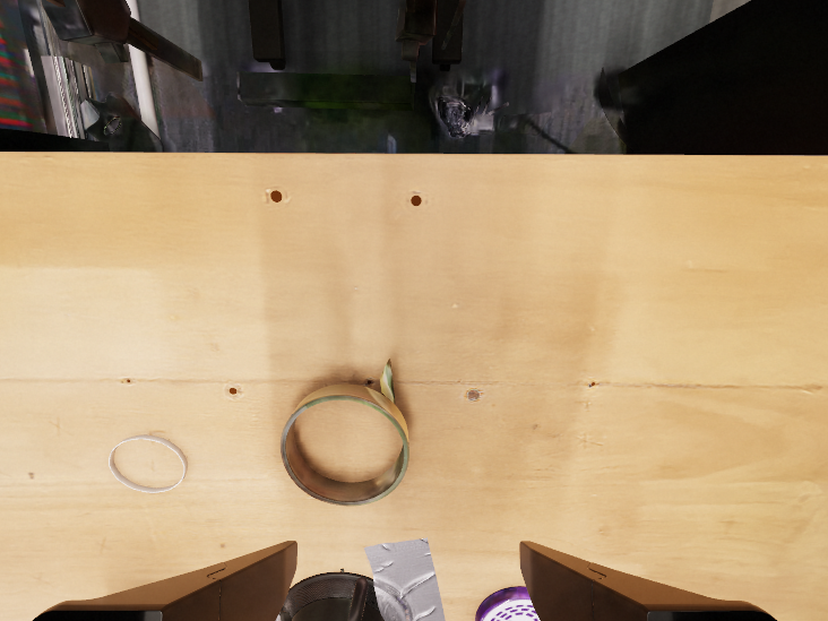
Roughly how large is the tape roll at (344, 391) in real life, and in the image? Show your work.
Actual size ≈ 8.3 cm
Edges: (286, 471), (404, 420)
Apparent size = sqrt((404 - 286)^2 + (471 - 420)^2) = 129 px
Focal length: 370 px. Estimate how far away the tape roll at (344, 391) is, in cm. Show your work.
Distance = focal length * actual size / apparent size = 370 * 8.3 / 129 = 23.8 cm
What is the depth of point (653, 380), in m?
0.245
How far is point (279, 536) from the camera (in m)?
0.281
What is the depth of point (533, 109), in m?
0.989
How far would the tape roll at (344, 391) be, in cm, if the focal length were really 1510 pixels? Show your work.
Distance = focal length * actual size / apparent size = 1510 * 8.3 / 129 = 97.2 cm
